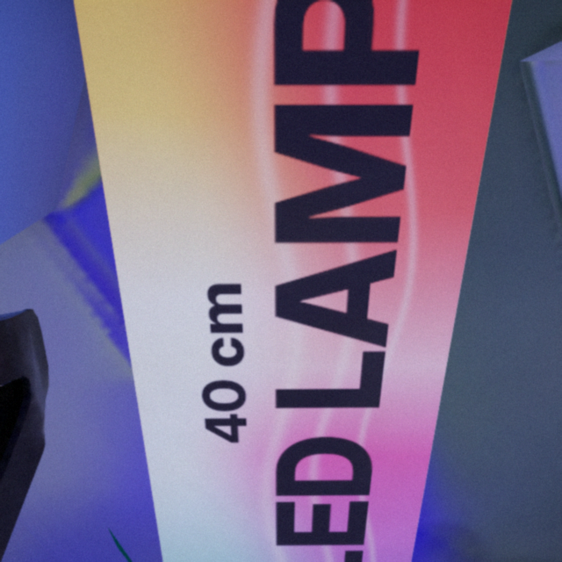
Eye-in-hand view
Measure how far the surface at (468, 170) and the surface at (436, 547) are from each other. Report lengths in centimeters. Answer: 20.1 centimeters.
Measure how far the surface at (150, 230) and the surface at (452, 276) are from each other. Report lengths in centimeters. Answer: 6.5 centimeters.
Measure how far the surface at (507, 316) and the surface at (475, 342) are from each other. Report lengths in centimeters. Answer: 1.5 centimeters.
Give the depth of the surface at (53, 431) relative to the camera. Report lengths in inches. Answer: 9.2 inches.
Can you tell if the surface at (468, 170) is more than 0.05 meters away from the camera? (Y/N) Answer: Y.
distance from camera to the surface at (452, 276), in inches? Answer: 5.0 inches.
